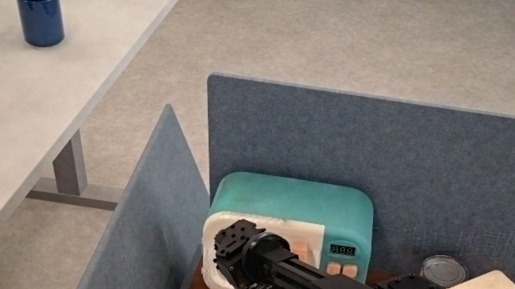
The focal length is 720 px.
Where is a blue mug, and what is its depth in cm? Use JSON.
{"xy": [50, 33], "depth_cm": 141.8}
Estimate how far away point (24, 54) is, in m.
1.41
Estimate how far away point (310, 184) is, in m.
0.97
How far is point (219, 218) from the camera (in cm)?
90.9
